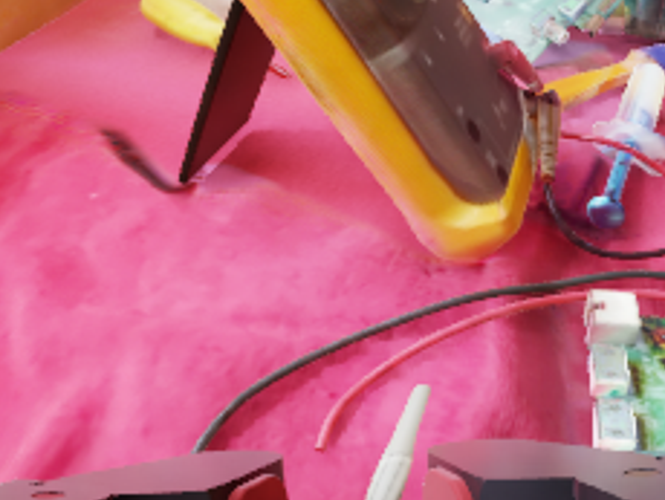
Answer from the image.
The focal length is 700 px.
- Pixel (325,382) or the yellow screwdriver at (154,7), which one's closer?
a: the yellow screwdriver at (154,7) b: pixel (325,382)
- b
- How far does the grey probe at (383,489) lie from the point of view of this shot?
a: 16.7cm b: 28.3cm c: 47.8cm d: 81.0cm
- a
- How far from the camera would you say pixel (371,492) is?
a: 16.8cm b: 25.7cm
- a
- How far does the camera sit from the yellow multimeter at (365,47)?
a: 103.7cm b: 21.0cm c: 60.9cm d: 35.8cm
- b
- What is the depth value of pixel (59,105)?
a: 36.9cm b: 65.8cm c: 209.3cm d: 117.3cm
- a
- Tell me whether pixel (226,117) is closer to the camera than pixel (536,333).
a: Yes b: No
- b
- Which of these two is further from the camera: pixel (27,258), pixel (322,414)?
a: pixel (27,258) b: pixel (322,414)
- a
